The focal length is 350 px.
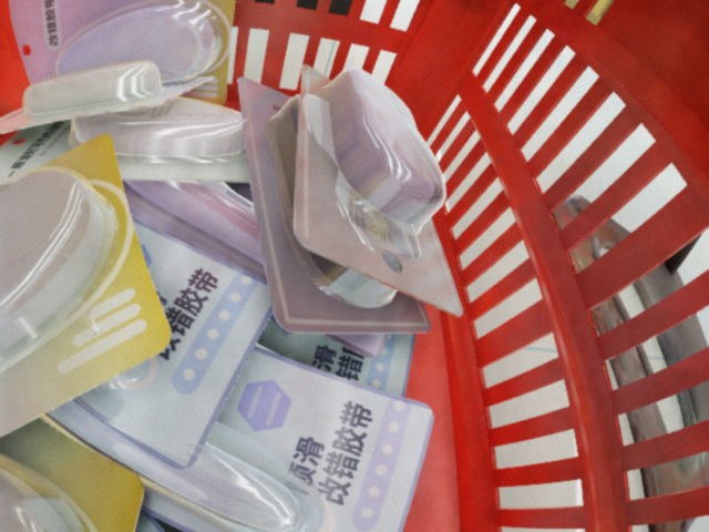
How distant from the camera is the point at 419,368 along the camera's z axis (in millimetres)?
120

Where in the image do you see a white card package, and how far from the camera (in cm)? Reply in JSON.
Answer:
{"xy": [85, 91], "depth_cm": 9.2}

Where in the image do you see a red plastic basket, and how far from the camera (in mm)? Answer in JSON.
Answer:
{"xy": [445, 358], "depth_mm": 124}

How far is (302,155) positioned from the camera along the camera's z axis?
0.095 m

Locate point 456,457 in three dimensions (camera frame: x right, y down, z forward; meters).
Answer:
(0.035, 0.065, 0.105)

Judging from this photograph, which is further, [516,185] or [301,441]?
[516,185]

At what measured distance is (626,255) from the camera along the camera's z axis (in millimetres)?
69

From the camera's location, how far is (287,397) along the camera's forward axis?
0.276ft

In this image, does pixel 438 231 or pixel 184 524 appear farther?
pixel 438 231

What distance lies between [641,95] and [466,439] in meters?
0.115

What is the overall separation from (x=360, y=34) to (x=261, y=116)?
69 millimetres

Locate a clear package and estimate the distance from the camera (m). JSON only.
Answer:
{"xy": [369, 146], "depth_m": 0.094}

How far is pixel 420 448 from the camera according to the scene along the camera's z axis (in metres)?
0.084

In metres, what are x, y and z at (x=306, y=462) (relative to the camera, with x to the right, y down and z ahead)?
(-0.012, 0.048, 0.077)

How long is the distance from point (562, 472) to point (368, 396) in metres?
0.059

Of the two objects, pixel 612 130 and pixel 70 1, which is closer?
pixel 612 130

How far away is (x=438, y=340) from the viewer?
128 millimetres

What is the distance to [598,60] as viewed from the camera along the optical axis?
0.074 meters

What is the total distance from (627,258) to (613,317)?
0.121m

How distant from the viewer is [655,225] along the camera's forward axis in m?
0.061
